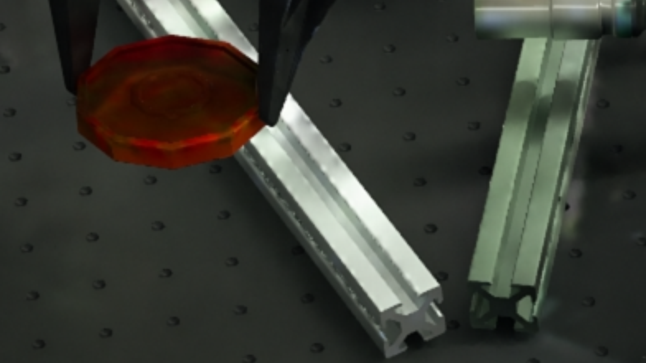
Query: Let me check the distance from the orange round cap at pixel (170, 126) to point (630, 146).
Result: About 0.31 m
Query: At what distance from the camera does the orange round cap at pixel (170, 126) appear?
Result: About 1.26 m
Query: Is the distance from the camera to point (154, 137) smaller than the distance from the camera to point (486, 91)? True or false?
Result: True
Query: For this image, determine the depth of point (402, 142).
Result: About 1.53 m
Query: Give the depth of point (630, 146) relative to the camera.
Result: About 1.52 m
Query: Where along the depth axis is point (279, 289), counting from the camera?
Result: About 1.48 m
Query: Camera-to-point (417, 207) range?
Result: About 1.51 m
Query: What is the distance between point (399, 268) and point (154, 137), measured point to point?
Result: About 0.22 m
